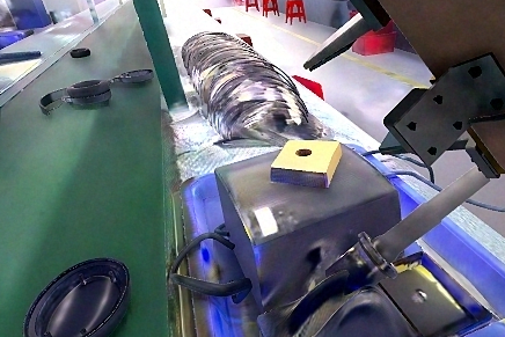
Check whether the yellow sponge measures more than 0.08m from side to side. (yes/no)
No
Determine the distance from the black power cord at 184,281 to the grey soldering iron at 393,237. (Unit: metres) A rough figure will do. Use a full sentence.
A straight line from the black power cord at 184,281 to the grey soldering iron at 393,237 would be 0.19m long.
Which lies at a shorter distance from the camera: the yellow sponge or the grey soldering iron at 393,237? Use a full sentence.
Between the yellow sponge and the grey soldering iron at 393,237, the one that comes first in depth is the grey soldering iron.
